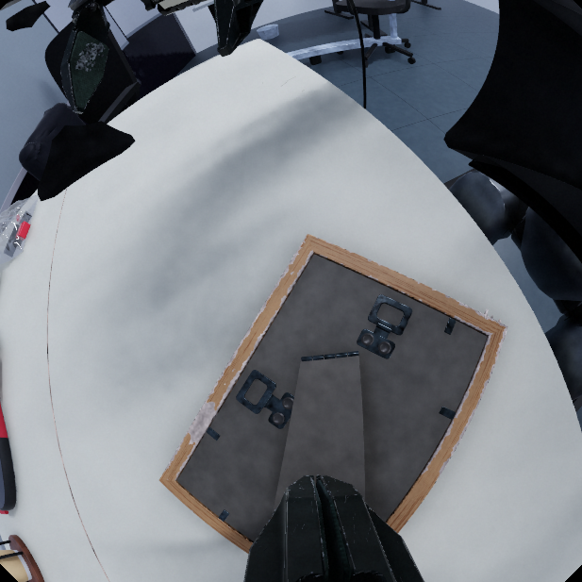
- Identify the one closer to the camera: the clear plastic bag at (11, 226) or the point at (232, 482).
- Of the clear plastic bag at (11, 226) and the point at (232, 482), nearest the camera position is the point at (232, 482).
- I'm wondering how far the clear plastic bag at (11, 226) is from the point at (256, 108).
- A straight line from the point at (256, 108) to the clear plastic bag at (11, 226) would be 0.480 metres long.
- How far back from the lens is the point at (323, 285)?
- The point at (323, 285) appears at a camera distance of 0.143 metres.
